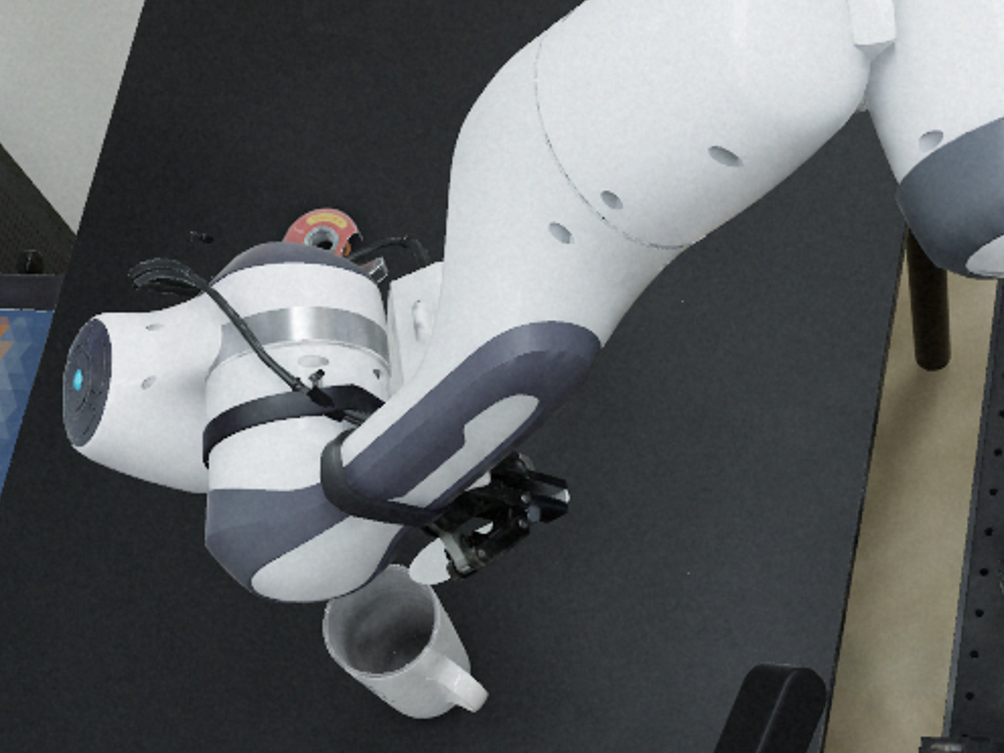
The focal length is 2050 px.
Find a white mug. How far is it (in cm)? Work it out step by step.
Pixel: (416, 634)
Edges: (359, 680), (452, 627)
Apparent size = sqrt((452 - 359)^2 + (680 - 627)^2) = 107 px
True size: about 7.9 cm
Distance = focal length * true size / apparent size = 2050 * 7.9 / 107 = 151.4 cm
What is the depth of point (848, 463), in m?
1.506
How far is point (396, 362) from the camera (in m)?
1.152
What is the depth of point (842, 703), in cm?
221.1
